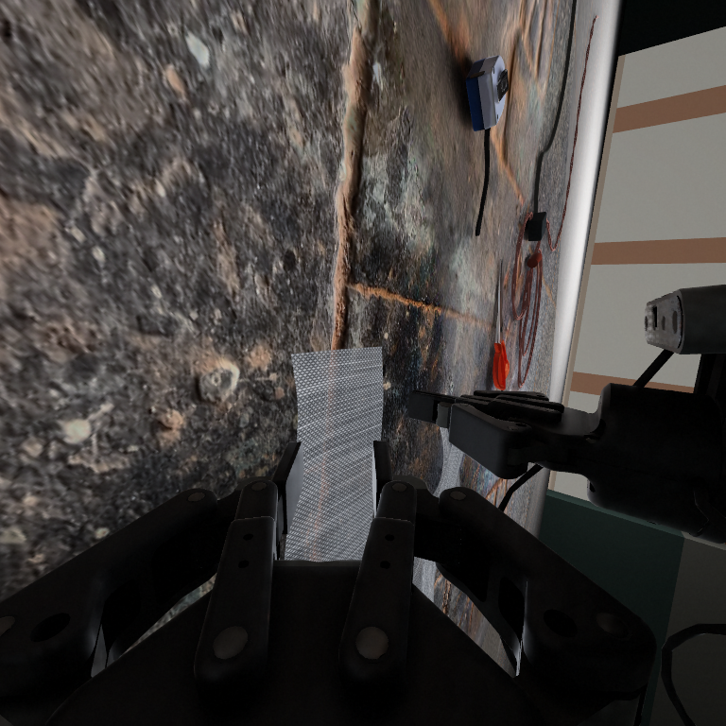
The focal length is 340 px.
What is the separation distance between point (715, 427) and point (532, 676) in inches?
6.59

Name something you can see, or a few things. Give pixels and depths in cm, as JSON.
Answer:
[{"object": "small black box", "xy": [541, 218], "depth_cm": 69.3}, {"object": "orange handled scissors", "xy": [500, 362], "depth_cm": 61.6}]

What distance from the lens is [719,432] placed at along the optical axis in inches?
6.34

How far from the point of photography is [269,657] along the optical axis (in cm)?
6.4

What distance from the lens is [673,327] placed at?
0.510 feet

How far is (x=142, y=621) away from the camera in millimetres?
91

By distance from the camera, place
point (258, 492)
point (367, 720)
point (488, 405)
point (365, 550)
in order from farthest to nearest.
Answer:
point (488, 405), point (258, 492), point (365, 550), point (367, 720)

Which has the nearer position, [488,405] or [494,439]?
[494,439]

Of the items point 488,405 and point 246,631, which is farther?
point 488,405

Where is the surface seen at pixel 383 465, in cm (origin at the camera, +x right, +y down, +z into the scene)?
(0.8, 4.0, 13.5)

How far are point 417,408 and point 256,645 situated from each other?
221 millimetres

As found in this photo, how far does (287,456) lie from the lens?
0.471 ft

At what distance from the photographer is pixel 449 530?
0.106m

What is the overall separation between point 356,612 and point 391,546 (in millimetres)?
19

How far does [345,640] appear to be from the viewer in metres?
0.061

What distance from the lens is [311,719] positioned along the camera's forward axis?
0.180ft

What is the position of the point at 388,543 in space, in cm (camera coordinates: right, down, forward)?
(0.6, 4.5, 8.5)
